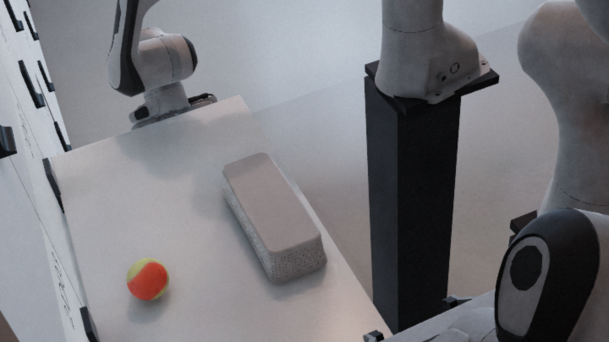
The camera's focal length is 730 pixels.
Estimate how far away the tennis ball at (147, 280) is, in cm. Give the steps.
True span ~ 6.5 cm
Edge pixels: (147, 257), (147, 300)
Span in pixels = 300 - 257 = 43 px
Depth = focal length * true span / span in pixels = 730 * 6.5 / 43 = 110.3 cm
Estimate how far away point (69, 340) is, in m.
0.866
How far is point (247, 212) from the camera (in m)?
1.164
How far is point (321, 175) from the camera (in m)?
2.416
